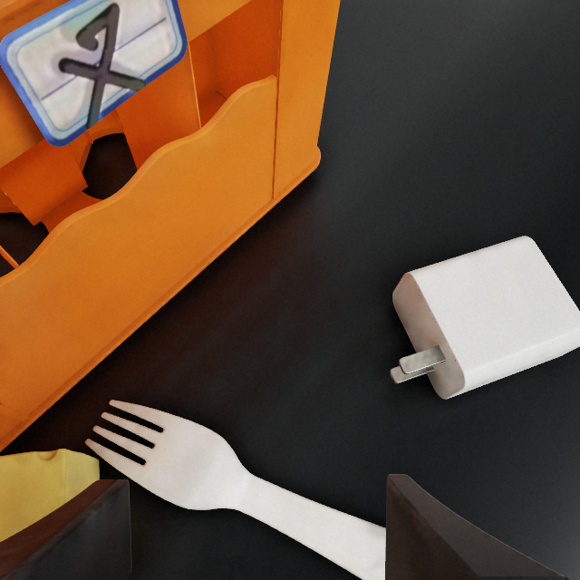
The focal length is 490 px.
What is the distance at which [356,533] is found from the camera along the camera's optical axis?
158 mm

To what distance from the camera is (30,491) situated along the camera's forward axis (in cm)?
13.2

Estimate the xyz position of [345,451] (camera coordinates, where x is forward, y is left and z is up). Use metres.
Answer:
(0.174, -0.020, -0.057)

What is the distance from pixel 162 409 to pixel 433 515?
0.117 metres

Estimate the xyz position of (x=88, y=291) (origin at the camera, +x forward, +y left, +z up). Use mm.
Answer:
(145, 59, 0)

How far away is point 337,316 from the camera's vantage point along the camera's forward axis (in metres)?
0.196

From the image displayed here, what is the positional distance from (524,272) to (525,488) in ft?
0.249

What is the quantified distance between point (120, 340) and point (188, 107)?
0.086 metres

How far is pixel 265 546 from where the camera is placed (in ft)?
0.525

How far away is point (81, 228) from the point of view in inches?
4.89

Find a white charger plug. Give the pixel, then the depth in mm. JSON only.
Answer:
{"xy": [489, 332], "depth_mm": 165}

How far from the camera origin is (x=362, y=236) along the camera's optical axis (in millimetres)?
212

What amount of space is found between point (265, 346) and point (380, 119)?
0.130m

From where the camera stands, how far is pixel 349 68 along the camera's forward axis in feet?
0.838

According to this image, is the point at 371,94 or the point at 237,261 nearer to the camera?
the point at 237,261

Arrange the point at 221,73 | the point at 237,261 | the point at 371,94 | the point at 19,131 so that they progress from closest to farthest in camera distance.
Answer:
the point at 19,131 < the point at 237,261 < the point at 221,73 < the point at 371,94

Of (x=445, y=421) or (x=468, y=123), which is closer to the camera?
(x=445, y=421)

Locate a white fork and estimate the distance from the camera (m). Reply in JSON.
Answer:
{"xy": [190, 454], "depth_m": 0.159}

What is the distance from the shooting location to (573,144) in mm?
242
